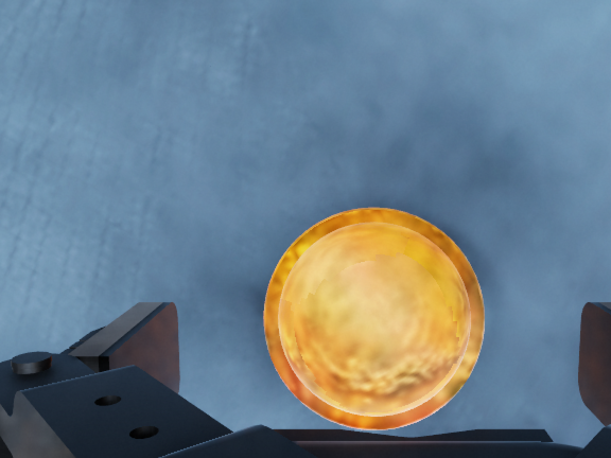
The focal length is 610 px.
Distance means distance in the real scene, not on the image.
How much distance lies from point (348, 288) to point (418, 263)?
0.64 inches

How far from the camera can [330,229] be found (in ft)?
0.478

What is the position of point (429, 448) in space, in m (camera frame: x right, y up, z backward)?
(0.013, -0.023, -0.062)

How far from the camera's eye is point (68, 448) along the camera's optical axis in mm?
52

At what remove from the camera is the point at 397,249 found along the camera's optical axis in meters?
0.129

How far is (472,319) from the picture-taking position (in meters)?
0.141

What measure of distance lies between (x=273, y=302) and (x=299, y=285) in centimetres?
1.5

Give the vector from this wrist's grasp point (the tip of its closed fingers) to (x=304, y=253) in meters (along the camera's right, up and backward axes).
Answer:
(-0.016, 0.019, -0.006)

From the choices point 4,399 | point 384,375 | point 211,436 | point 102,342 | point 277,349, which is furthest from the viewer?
point 277,349

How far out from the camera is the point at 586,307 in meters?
0.123

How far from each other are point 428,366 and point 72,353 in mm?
68

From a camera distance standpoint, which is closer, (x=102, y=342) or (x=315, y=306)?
(x=102, y=342)

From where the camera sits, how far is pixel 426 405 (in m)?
0.140

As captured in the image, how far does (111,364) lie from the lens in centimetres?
9.4

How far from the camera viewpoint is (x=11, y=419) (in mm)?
70

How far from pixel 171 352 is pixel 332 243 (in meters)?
0.041

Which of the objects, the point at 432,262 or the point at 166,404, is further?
the point at 432,262

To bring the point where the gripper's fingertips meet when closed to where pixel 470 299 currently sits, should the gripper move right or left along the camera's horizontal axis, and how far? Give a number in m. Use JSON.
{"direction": "right", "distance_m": 0.023}

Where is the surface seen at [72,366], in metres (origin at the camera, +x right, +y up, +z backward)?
(-0.032, -0.019, -0.086)

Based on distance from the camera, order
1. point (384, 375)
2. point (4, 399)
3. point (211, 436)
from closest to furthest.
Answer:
point (211, 436) < point (4, 399) < point (384, 375)

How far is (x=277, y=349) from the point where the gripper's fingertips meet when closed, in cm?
2.5

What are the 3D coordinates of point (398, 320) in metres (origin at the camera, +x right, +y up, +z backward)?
(0.019, -0.019, -0.122)

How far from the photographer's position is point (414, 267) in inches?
4.99

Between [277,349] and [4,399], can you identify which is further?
[277,349]

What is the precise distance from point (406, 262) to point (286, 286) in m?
0.028
